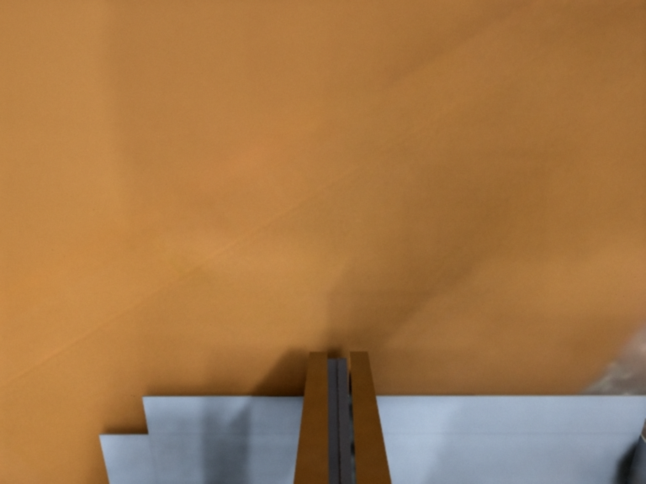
In this picture, how far from the camera is the spot at pixel (x=396, y=279)? Reply in plain English. Answer: It's roughly 16.2 cm from the lens.
Is the spot at pixel (x=48, y=407) further back in the scene than the spot at pixel (x=501, y=89)? Answer: Yes.
How far into the scene is the spot at pixel (x=511, y=57), counting from the camera? Reply in plain English. Answer: The spot at pixel (x=511, y=57) sits about 13.7 cm away.
